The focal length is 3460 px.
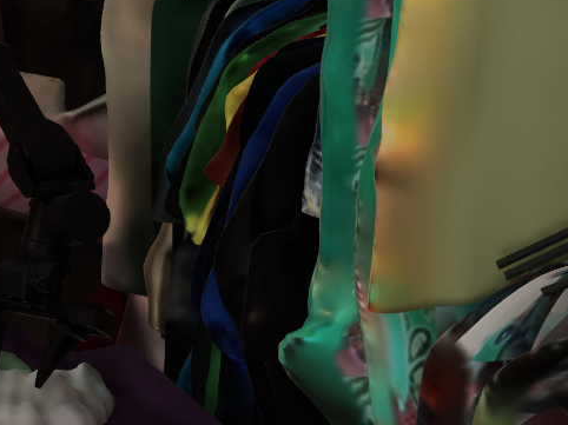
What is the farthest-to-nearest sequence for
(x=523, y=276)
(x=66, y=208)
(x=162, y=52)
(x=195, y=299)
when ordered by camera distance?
(x=162, y=52)
(x=195, y=299)
(x=66, y=208)
(x=523, y=276)

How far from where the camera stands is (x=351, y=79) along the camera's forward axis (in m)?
3.40

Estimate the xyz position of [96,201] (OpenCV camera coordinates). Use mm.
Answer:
(-205, -12, 3772)

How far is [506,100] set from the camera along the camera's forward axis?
3.27m

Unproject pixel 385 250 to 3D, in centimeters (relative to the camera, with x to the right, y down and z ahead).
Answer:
(9.6, 3.6, 327.1)

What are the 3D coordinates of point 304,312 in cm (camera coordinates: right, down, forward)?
(2.3, 11.3, 390.3)

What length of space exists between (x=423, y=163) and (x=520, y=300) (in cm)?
15.8

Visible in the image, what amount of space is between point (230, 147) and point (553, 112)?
31.84 inches

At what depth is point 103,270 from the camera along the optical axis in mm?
5006

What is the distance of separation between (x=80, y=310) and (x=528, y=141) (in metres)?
0.69

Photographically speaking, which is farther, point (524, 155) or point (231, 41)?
point (231, 41)

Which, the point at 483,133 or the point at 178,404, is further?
the point at 178,404

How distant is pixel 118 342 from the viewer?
5.36 m

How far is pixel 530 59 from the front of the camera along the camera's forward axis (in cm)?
326.4

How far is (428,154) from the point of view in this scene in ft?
10.70

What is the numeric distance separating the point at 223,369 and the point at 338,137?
25.46 inches

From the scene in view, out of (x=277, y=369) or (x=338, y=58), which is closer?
(x=338, y=58)

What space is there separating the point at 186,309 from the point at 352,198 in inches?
34.05

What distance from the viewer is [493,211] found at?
3300 mm

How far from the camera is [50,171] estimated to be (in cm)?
383.1

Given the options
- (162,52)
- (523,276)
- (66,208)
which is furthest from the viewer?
(162,52)

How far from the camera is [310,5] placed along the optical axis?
4132 millimetres

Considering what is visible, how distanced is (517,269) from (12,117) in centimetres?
83.3
